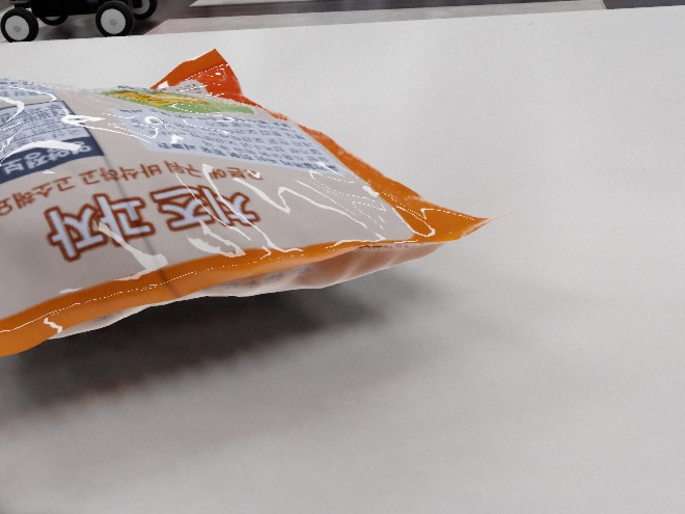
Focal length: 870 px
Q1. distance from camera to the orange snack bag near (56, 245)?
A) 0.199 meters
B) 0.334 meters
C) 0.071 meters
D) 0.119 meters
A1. A) 0.199 meters

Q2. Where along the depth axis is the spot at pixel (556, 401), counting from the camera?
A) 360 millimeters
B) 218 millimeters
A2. B) 218 millimeters

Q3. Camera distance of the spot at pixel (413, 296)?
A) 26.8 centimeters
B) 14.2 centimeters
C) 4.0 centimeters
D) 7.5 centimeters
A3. A) 26.8 centimeters

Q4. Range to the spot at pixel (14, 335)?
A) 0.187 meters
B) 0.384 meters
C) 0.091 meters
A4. A) 0.187 meters

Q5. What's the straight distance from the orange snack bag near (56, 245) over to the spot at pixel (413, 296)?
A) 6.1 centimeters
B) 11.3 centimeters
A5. B) 11.3 centimeters

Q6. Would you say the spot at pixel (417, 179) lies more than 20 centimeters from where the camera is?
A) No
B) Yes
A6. B) Yes

